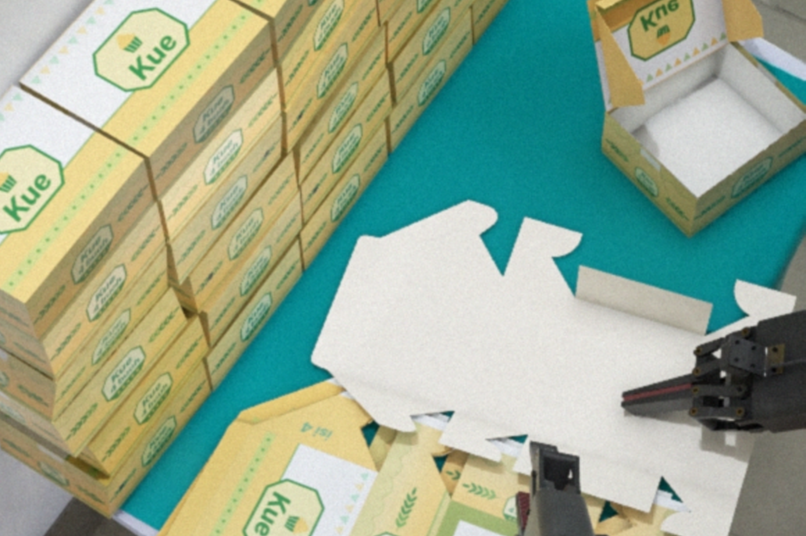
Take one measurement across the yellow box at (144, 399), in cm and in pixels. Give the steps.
Physical size ≈ 14.9 cm
Endpoints: (97, 468), (199, 320)
Size in the image = √((199 - 97)² + (468 - 320)²) = 180 px
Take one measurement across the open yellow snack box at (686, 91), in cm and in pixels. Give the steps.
Physical size ≈ 15.9 cm
Endpoints: (601, 137), (752, 57)
Size in the image = √((752 - 601)² + (137 - 57)²) = 171 px
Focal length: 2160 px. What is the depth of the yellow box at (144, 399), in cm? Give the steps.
Depth = focal length · physical size / size in the image = 2160 · 14.9 / 180 = 178.8 cm
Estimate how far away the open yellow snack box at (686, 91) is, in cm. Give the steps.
Depth = focal length · physical size / size in the image = 2160 · 15.9 / 171 = 200.8 cm
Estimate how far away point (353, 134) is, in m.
1.915
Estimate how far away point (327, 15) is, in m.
1.731
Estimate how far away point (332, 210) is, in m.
1.958
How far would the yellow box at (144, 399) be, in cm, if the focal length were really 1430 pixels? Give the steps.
Depth = focal length · physical size / size in the image = 1430 · 14.9 / 180 = 118.4 cm
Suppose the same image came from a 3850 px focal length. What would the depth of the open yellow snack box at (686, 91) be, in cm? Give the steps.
Depth = focal length · physical size / size in the image = 3850 · 15.9 / 171 = 358.0 cm
